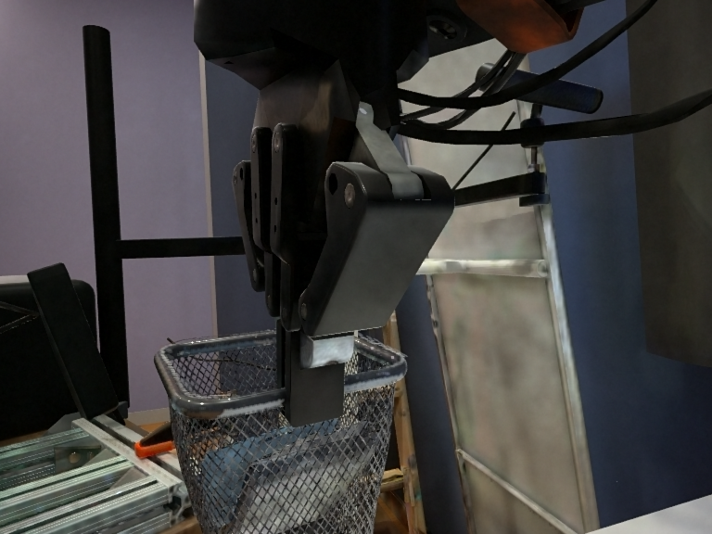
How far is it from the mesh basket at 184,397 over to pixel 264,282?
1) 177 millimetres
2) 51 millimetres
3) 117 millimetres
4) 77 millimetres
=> 2)
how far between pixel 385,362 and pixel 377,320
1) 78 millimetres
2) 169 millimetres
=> 1)
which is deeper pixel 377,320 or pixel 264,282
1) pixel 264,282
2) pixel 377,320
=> 1)
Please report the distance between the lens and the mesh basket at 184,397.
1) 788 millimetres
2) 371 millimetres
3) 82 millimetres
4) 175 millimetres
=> 4)
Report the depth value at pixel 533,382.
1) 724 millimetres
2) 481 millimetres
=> 1)
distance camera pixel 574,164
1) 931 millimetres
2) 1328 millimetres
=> 1)
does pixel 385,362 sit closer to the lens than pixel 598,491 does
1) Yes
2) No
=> 1)
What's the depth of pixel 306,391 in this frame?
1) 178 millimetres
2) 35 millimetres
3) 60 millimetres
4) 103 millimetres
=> 1)
